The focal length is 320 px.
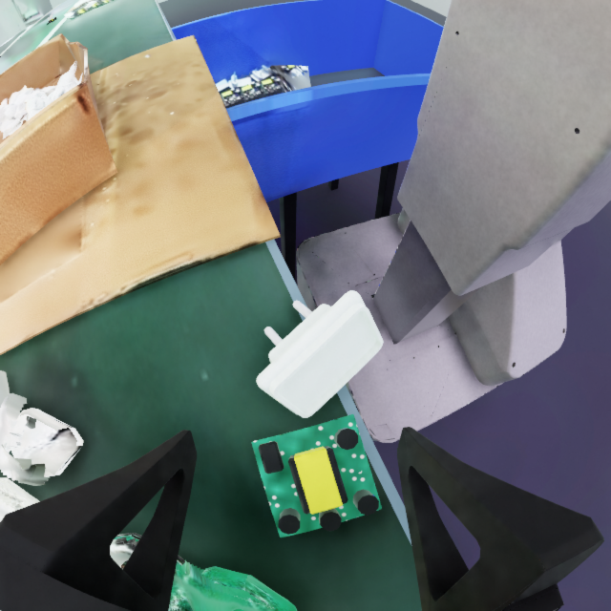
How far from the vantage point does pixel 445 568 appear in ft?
0.220

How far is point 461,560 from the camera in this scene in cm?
6.8

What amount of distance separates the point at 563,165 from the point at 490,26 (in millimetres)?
122

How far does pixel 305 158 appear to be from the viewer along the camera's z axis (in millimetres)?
445

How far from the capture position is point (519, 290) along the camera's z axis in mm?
482

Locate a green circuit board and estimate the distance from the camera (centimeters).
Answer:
(330, 459), 11.1 centimeters

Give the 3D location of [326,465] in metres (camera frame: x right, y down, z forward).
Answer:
(0.008, 0.061, 0.110)

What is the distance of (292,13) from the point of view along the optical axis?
519mm

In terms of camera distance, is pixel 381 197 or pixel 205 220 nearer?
pixel 205 220

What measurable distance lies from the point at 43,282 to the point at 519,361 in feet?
2.288

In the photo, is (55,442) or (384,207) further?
(384,207)

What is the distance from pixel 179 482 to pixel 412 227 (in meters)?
0.425

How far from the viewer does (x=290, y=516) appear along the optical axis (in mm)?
104

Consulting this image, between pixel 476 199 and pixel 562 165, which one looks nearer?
pixel 562 165

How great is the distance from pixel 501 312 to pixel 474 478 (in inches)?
21.90

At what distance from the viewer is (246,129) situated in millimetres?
344

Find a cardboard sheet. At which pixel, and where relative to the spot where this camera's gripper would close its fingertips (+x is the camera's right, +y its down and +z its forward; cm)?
(171, 165), offset (-8.8, -14.6, 8.0)

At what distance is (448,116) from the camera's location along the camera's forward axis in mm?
245

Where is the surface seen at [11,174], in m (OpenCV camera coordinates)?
(-0.187, -0.084, 0.126)
